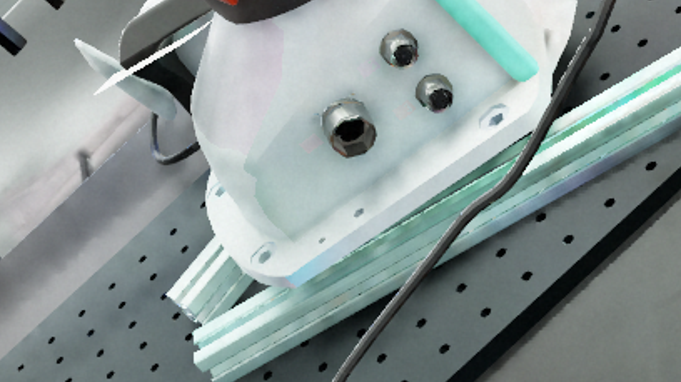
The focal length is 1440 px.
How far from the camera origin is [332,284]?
2.328 feet

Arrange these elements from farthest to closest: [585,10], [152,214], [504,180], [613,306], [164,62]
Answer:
[152,214], [164,62], [585,10], [613,306], [504,180]

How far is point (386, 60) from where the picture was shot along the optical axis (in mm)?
663

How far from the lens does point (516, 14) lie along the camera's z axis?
680 millimetres

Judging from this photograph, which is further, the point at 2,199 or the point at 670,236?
the point at 2,199

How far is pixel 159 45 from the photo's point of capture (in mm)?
867

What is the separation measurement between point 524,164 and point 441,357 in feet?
0.771

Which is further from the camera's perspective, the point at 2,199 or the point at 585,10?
the point at 2,199

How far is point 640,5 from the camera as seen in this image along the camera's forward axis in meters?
0.757

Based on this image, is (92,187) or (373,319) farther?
(92,187)

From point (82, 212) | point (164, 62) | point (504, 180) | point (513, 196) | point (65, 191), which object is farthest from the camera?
point (65, 191)

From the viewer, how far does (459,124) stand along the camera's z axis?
2.260 ft

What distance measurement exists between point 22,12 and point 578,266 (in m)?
1.301

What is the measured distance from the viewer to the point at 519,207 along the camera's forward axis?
2.267 feet

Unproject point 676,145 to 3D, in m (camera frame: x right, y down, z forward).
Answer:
(0.155, -0.021, 0.667)

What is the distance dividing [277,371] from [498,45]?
200 millimetres

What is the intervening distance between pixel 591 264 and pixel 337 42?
6.08 inches

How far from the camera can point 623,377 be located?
61.3 centimetres

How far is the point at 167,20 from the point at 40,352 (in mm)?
219

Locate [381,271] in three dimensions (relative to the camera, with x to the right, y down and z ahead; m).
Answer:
(0.020, 0.040, 0.717)

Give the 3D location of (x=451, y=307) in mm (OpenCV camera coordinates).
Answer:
(53, 55, 684)

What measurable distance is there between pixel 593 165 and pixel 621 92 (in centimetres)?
3.7

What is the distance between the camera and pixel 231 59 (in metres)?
0.688
